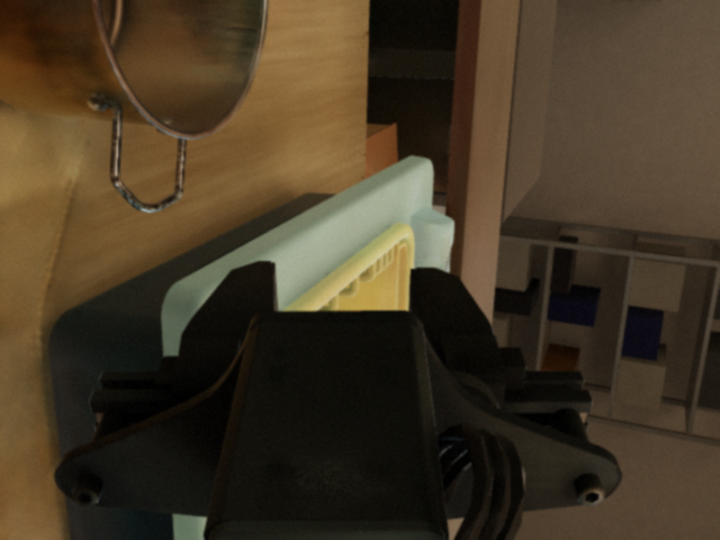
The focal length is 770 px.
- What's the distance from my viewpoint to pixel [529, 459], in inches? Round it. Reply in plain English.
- The depth is 5 in.
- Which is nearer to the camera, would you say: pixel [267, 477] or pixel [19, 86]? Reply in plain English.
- Pixel [267, 477] is the nearer one.
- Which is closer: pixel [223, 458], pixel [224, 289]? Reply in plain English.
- That's pixel [223, 458].
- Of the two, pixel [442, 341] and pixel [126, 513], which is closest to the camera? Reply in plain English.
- Should be pixel [442, 341].
